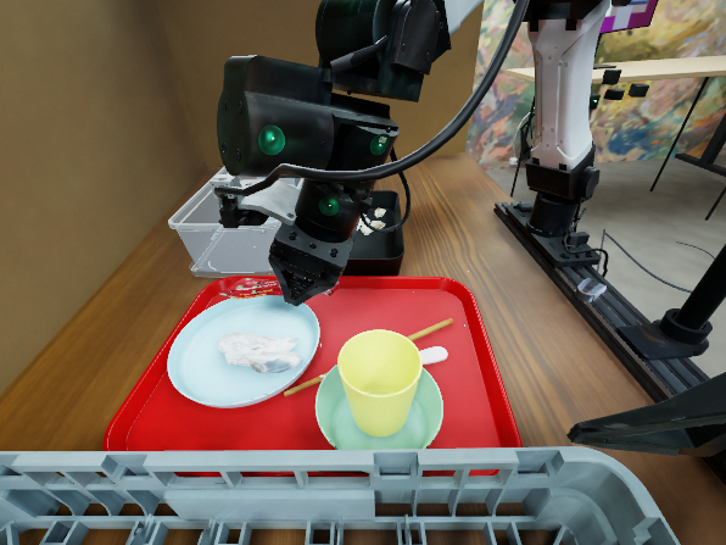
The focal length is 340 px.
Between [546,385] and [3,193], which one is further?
[3,193]

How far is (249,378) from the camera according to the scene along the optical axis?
398 mm

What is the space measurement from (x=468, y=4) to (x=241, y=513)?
42.1cm

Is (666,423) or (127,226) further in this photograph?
(127,226)

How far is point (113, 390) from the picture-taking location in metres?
0.398

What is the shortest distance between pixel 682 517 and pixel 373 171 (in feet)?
1.257

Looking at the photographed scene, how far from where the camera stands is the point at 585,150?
47.7 cm

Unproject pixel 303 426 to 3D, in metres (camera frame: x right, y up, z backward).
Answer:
(-0.062, -0.160, -0.352)

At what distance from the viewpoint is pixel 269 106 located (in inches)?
7.76

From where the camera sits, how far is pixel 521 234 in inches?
24.70

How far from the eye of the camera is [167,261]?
0.624 m

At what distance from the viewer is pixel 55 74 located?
0.509 meters

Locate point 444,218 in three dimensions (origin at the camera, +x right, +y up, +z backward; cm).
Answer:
(16.9, 11.3, -72.2)

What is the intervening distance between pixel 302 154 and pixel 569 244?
0.499 m

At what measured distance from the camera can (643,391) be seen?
0.381m

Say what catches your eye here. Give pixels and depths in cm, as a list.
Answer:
- red snack wrapper (253,287): 39.0 cm
- yellow cup (367,359): 35.4 cm
- gray dishwasher rack (625,535): 21.6 cm
- white crumpled napkin (279,360): 40.0 cm

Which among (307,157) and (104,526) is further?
(104,526)

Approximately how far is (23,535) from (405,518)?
0.327m
